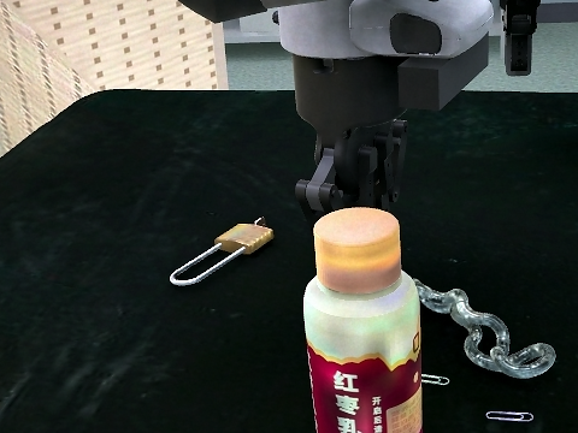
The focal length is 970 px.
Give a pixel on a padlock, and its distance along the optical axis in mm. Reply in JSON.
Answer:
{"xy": [254, 238], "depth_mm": 803}

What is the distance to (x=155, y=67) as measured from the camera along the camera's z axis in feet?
5.47

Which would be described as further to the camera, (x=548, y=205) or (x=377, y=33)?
(x=548, y=205)

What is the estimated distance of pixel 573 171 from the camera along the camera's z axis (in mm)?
898

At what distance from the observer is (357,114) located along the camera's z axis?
0.61m

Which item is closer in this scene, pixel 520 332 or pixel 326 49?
pixel 326 49

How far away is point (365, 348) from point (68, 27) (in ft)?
3.87

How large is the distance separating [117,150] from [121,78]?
0.59m

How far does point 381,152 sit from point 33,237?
1.206ft

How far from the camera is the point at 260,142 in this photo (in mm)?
1034

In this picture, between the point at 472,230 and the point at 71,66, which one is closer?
the point at 472,230

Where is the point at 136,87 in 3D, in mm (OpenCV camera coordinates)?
(-259, -220, 1644)

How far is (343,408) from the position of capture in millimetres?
475

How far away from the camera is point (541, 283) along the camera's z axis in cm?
72.4

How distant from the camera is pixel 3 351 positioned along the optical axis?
0.70m

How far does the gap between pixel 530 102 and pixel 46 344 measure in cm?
61.4

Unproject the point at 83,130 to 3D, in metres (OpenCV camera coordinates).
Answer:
(-0.236, -0.099, 1.112)

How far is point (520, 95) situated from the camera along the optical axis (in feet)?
3.59
